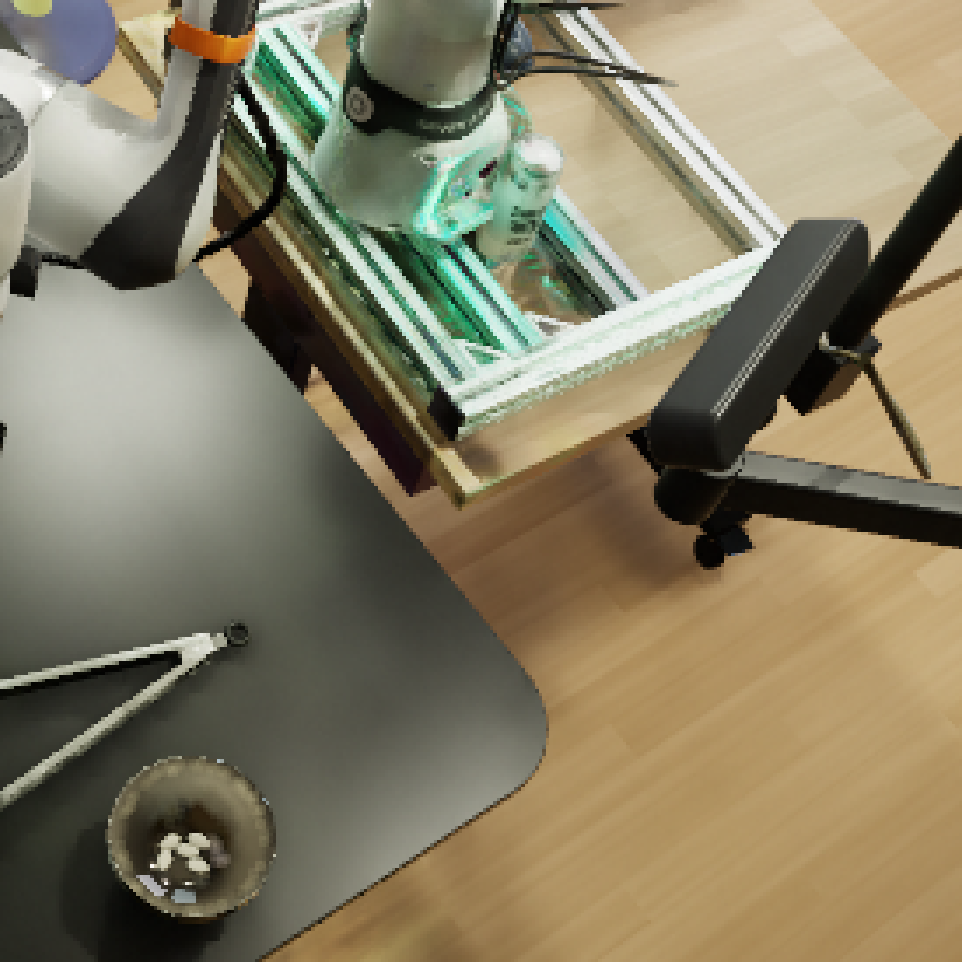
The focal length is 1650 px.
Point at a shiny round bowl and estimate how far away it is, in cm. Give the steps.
Location: (197, 799)
Edges: (109, 839), (276, 839)
Size in pixels = 276 − 109 = 167 px
Real size ≈ 12.2 cm
Distance from the camera = focal length × real size / size in pixels = 1650 × 12.2 / 167 = 120.5 cm
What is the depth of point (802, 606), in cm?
231.9
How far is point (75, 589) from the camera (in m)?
1.342
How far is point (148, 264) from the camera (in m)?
0.994
